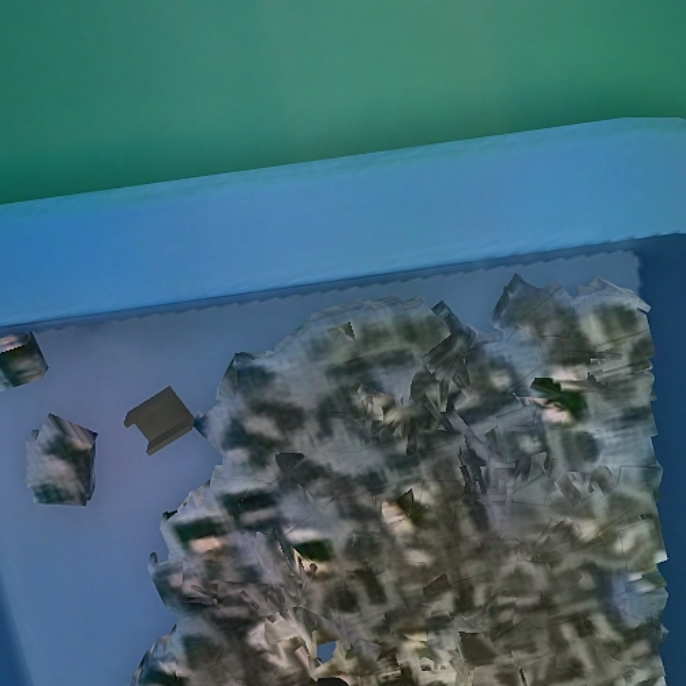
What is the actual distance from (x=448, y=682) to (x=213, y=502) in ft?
0.134

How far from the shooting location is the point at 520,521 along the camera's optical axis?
12.5 centimetres

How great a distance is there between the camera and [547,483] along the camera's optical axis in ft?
0.404

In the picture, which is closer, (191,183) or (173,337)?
(191,183)

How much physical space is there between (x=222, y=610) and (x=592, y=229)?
0.227ft

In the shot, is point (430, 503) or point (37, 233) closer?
point (37, 233)

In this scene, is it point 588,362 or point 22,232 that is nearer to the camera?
point 22,232

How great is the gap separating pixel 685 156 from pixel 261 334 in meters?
0.053

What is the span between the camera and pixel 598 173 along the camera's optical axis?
0.097 m

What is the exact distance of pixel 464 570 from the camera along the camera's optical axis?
127mm

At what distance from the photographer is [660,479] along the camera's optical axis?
0.405 ft

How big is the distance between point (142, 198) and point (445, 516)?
0.188 feet

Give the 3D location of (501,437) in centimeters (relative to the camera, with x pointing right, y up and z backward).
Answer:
(2.0, -1.2, -12.1)

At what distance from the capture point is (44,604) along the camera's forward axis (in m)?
0.131

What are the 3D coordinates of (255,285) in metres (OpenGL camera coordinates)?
(-0.009, 0.006, -0.099)

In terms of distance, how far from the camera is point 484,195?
0.317 ft

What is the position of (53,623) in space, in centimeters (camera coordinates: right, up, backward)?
(-4.0, -3.9, -13.3)

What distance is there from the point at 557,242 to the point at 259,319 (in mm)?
39

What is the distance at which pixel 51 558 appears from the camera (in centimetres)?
12.9

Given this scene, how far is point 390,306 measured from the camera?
115mm
